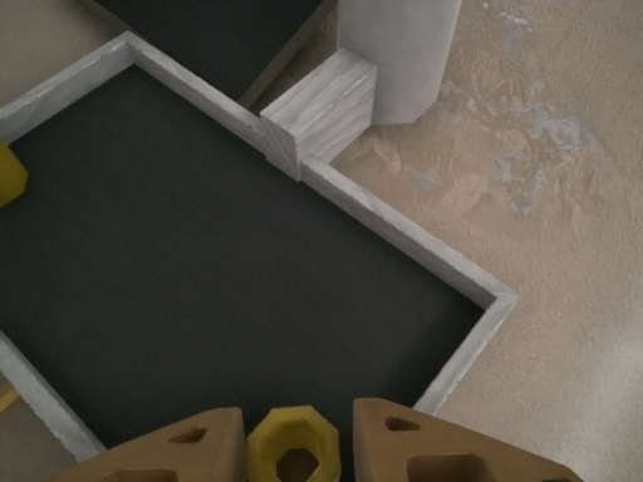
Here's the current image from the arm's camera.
Q: How far off is the spot at column 234, row 465 from whoever took this picture? [cm] Tell me briefly.
A: I'd say 8.2 centimetres.
Q: Which is further off, the spot at column 627, row 348 or the spot at column 87, row 426? Tell me briefly.
A: It would be the spot at column 627, row 348.
Q: I'd like the distance from the camera to the spot at column 92, row 59. [cm] Tell me briefly.
A: The camera is 15.3 centimetres from the spot at column 92, row 59.
Q: How far away does the spot at column 161, row 29 sit from the point where this was shot? [cm] Tell me briefly.
A: The spot at column 161, row 29 sits about 15.6 centimetres away.
Q: Estimate the camera's range to the spot at column 307, row 254. [cm] Tell me briefly.
A: The camera is 12.9 centimetres from the spot at column 307, row 254.
Q: Could you estimate how far the spot at column 261, row 372 is from the camera? [cm] Tell me briefly.
A: Looks like 11.3 centimetres.
